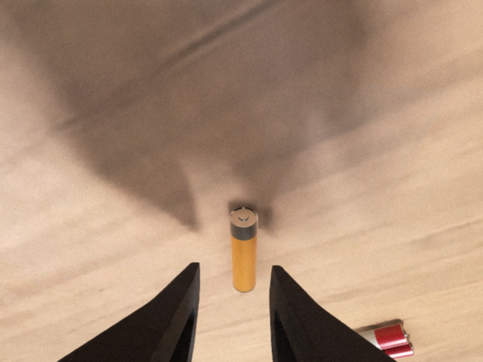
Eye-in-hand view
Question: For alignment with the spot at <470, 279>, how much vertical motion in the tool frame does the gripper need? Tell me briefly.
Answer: Target offset 2.4 centimeters down.

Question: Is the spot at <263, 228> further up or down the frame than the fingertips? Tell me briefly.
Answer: The spot at <263, 228> is further up in the frame.

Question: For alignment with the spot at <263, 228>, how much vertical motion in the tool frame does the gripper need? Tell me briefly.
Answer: Target offset 0.9 centimeters up.

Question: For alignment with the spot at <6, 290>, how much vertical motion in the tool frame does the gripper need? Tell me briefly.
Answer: Target offset 3.8 centimeters down.

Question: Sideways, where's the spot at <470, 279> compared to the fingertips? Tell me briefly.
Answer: That's 10.7 centimeters right.

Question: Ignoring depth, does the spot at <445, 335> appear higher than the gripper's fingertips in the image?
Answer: No.

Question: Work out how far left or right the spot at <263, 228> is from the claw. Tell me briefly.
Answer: From here, 1.1 centimeters right.

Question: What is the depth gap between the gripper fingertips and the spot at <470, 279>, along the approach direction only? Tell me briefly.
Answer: Roughly 2.7 centimeters ahead of the tips.

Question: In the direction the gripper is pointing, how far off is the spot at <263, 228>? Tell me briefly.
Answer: 1.8 centimeters in the pointing direction.

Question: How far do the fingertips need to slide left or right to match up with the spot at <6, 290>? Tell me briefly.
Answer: Estimate: 11.5 centimeters left.

